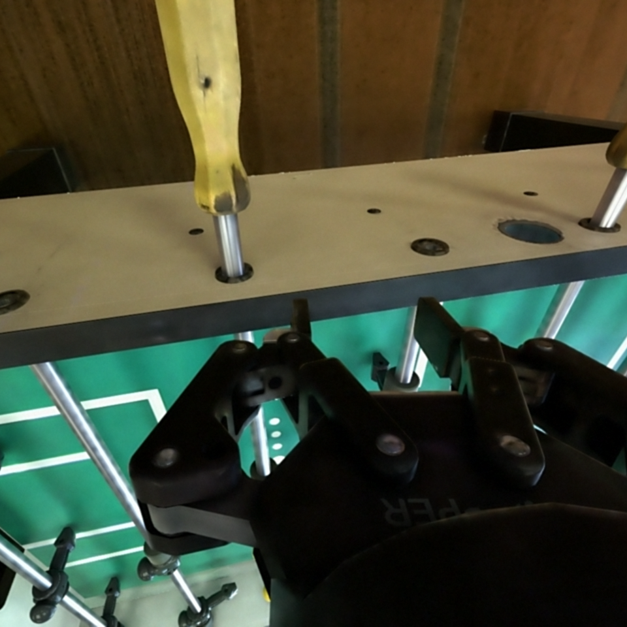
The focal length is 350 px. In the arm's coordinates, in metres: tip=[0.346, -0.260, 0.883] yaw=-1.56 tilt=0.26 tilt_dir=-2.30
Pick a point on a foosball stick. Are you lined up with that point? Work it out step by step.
Foosball stick: pixel (210, 46)
Where the gripper would land: (234, 111)
Offset right in the image ≈ -0.058 m
Offset up in the image ≈ 0.107 m
Image right, in the arm's axes = (cos(yaw), sin(yaw)) = (cos(-1.56), sin(-1.56)) = (0.011, -1.000)
Image up, in the arm's axes = (-sin(yaw), cos(yaw)) = (1.000, 0.011)
Move = offset right · image right + offset up · image up = -0.058 · (0.011, -1.000) + 0.107 · (1.000, 0.011) = (0.106, 0.059) m
Goal = tip + move = (0.346, -0.260) + (0.106, 0.059) = (0.452, -0.201) m
Distance to move = √(0.106² + 0.059²) = 0.121 m
Lined up (within 0.02 m)? 0.121 ≥ 0.02, so no
